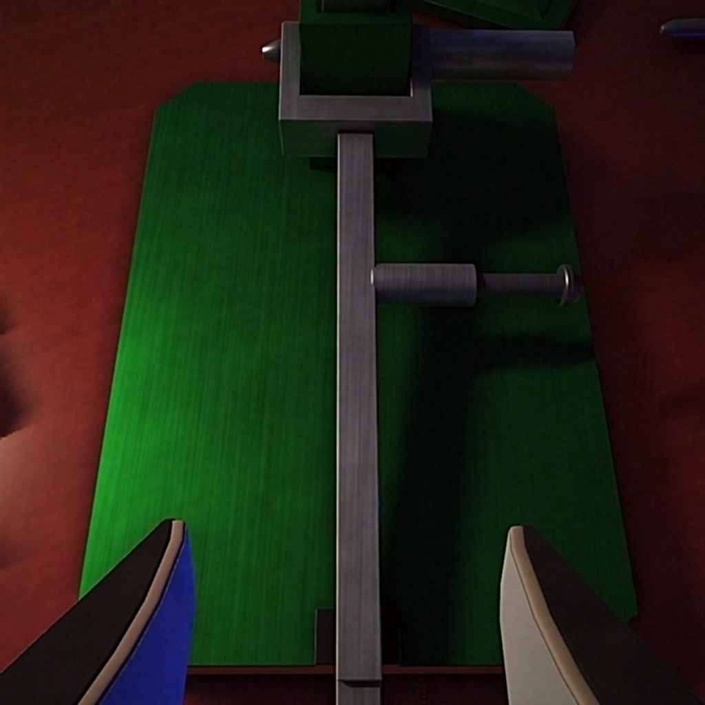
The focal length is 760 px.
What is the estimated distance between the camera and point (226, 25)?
0.819ft

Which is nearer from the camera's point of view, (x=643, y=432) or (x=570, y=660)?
(x=570, y=660)

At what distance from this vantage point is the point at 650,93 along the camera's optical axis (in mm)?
236

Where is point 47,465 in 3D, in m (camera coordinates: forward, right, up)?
(0.180, -0.072, -0.027)

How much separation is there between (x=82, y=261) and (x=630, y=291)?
0.15m

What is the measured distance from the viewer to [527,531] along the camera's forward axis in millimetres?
97

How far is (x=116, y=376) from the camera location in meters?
0.17

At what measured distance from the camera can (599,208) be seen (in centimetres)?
21.5

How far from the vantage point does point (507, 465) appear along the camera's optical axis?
162 mm

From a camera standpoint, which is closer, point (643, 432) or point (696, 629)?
point (696, 629)

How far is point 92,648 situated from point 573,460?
114 mm

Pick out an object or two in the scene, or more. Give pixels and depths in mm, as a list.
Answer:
- pin (687, 32): 237 mm
- grey forked lever (342, 136): 168 mm

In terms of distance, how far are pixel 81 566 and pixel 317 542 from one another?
56mm

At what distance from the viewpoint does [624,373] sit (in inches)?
7.53

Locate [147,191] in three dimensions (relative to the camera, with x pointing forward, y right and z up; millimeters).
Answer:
(196, -53, 42)

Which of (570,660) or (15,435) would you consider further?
(15,435)

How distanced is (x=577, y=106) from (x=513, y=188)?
57mm

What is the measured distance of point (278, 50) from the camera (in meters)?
0.18
